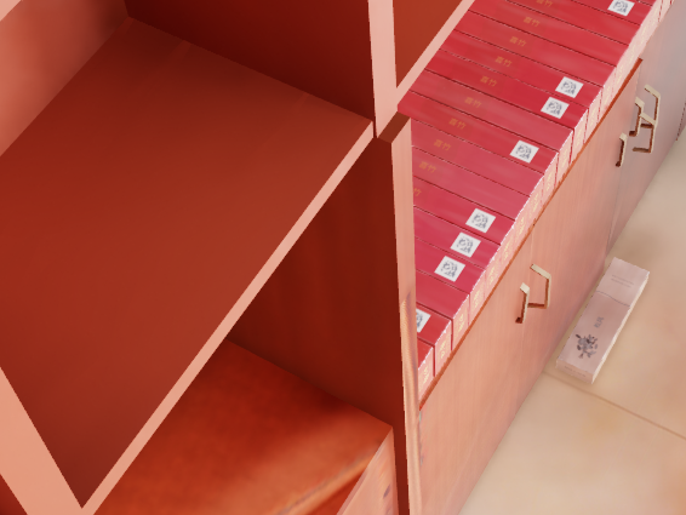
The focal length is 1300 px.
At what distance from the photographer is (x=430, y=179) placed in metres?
1.946

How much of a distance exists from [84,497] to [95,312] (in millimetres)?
178

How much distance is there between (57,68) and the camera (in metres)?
1.292

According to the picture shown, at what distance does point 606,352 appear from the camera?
8.637ft

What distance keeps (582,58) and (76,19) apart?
1.007m

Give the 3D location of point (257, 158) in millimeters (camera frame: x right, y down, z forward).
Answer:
(-82, -96, 1248)

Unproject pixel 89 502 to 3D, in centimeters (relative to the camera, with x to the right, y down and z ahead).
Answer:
(-20.8, 20.1, 106.6)

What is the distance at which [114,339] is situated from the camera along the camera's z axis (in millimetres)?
1146

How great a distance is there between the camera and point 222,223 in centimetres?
120.8

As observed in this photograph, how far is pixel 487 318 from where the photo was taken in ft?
6.613

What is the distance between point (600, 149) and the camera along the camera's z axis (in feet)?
7.303

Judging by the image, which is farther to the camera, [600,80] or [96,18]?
[600,80]

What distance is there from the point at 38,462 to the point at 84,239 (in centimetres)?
30.7

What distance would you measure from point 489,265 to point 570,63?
40.0 centimetres

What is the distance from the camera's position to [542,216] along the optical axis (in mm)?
2061

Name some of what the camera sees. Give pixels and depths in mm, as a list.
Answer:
- red carton (493, 9): 2129 mm

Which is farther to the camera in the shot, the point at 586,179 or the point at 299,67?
the point at 586,179

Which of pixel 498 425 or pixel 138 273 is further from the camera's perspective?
pixel 498 425
